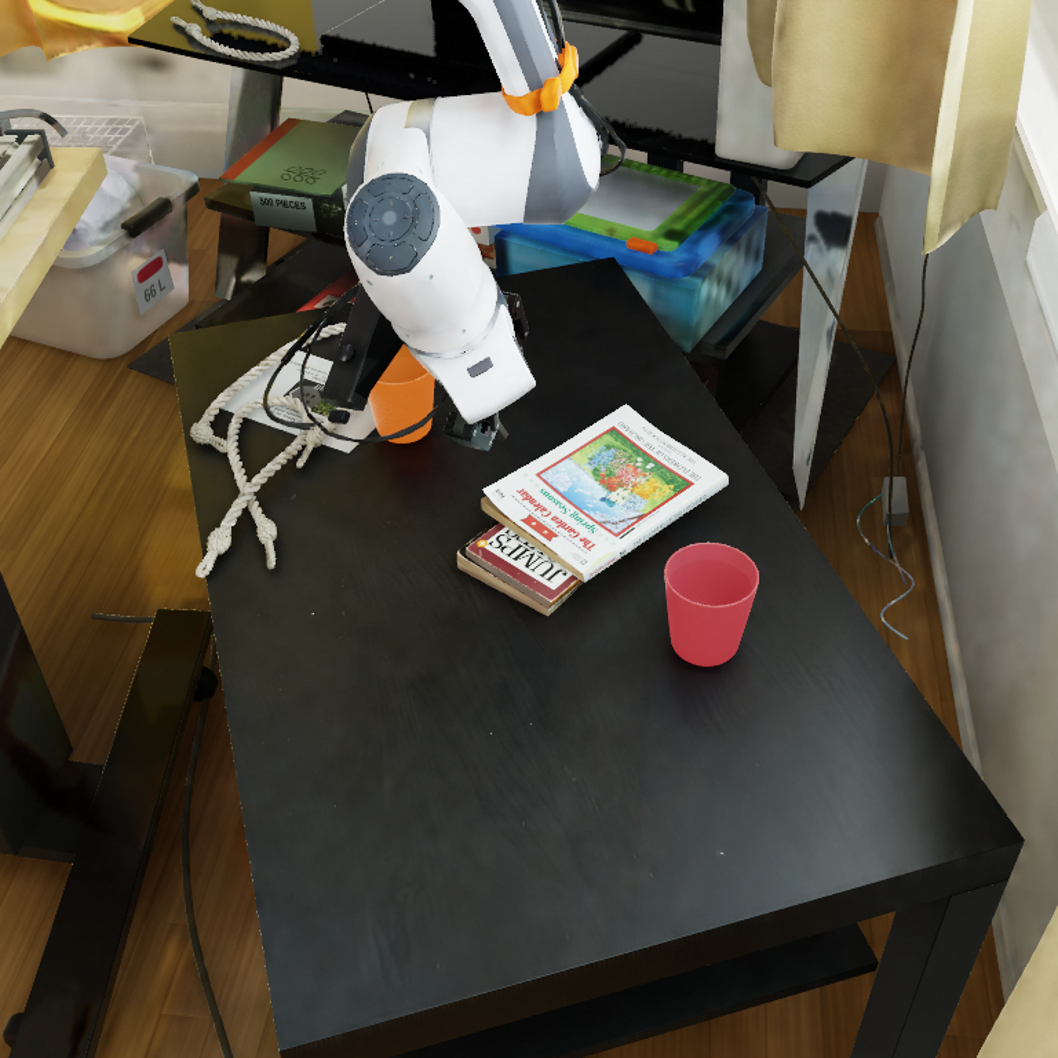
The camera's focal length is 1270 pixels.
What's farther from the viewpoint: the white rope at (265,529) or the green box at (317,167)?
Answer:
The green box
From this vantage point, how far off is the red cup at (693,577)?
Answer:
About 1.07 metres
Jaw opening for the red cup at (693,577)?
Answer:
About 0.07 metres
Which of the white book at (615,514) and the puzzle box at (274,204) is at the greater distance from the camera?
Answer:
The puzzle box
